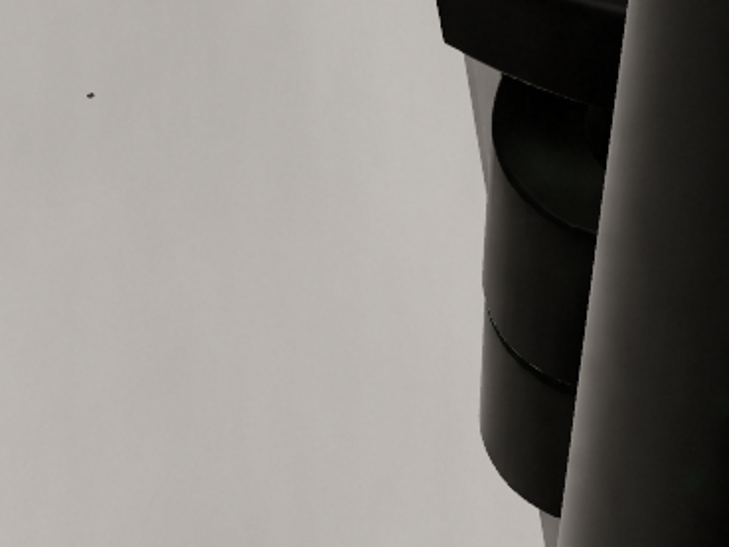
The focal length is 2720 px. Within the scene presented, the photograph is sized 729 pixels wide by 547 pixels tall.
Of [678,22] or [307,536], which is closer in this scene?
[678,22]

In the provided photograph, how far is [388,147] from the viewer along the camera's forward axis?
0.512 m

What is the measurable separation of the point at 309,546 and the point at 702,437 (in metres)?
0.300

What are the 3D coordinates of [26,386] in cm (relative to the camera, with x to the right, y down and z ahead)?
(-6.0, 2.0, 48.6)

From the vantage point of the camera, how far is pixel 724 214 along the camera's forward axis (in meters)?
0.153

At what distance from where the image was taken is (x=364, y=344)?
0.490 m

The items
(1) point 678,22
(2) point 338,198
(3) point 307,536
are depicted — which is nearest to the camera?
(1) point 678,22

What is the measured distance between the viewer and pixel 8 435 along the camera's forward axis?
1.579ft

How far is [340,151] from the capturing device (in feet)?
1.679

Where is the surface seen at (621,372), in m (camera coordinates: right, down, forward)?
(0.017, 0.007, 0.181)

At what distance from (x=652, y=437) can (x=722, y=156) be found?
3.6 cm

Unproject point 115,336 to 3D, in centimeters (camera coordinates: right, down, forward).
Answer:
(-4.5, 1.1, 49.1)

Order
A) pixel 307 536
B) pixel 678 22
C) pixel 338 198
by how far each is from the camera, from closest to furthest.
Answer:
1. pixel 678 22
2. pixel 307 536
3. pixel 338 198

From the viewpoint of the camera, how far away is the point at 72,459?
47.9 cm

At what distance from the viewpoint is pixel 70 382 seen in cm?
48.7

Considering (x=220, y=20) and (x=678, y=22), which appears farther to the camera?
(x=220, y=20)

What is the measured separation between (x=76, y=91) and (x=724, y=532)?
350 millimetres

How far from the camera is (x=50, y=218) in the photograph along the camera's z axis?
50.4 centimetres

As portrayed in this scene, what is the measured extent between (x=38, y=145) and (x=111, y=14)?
32mm

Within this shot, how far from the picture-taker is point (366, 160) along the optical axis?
510mm

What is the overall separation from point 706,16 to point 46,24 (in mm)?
394

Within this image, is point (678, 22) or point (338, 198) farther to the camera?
point (338, 198)

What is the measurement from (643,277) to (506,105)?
0.055 m
